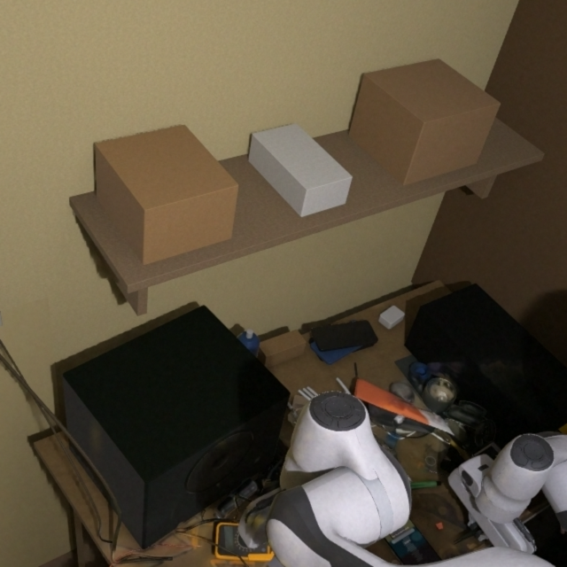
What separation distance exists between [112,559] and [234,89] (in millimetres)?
861

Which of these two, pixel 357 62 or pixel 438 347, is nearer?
pixel 357 62

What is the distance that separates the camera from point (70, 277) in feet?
4.403

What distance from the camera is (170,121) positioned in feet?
4.041

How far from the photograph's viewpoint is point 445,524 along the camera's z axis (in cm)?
147.2

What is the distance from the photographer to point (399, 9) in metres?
1.358

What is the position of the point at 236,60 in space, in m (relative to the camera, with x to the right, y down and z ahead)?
(-0.078, -0.374, 1.225)

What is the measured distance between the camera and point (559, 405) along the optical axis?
1554 millimetres

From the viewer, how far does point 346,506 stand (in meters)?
0.826

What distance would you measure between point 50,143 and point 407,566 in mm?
803

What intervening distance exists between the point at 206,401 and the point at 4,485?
0.659 m

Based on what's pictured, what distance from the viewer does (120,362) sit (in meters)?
1.335

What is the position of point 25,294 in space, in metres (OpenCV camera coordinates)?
(-0.463, 0.020, 1.307)

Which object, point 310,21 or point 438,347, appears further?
point 438,347

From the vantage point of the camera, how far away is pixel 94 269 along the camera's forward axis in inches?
53.66

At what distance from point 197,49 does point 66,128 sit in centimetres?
24.2

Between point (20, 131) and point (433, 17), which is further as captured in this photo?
point (433, 17)

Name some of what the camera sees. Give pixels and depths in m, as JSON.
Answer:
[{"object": "black rounded slab", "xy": [337, 338], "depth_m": 1.750}, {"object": "black loudspeaker", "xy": [170, 437], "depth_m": 1.239}, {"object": "blue tape roll", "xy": [426, 370], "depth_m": 1.726}]
